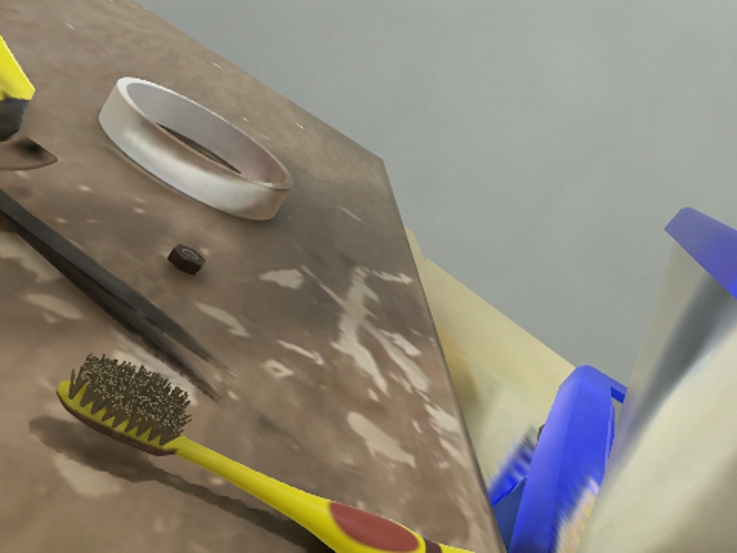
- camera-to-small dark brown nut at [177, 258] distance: 28.3 centimeters
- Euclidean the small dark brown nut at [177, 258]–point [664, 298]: 36.5 centimeters
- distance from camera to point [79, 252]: 24.3 centimeters
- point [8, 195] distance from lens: 25.3 centimeters
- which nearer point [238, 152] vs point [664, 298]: Point [238, 152]
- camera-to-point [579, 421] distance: 46.6 centimeters
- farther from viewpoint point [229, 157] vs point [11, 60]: Point [229, 157]
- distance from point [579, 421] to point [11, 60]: 34.1 centimeters
